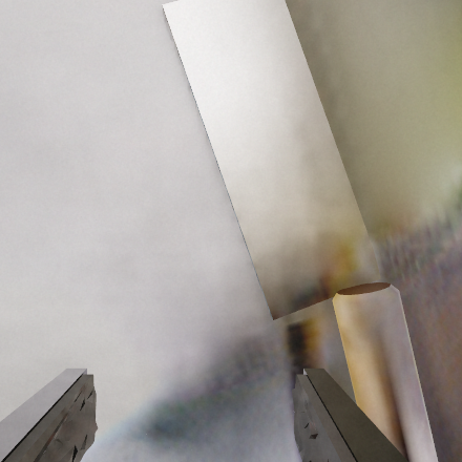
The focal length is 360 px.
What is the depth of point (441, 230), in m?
0.13
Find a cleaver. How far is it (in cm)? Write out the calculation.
Pixel: (256, 148)
Opposite edges: (251, 258), (361, 216)
Size in pixels = √((361 − 251)² + (258 − 216)²) = 118 px
Real size ≈ 5.5 cm
Depth = focal length × real size / size in pixels = 360 × 5.5 / 118 = 16.8 cm
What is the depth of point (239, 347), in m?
0.16
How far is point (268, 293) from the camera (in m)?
0.16
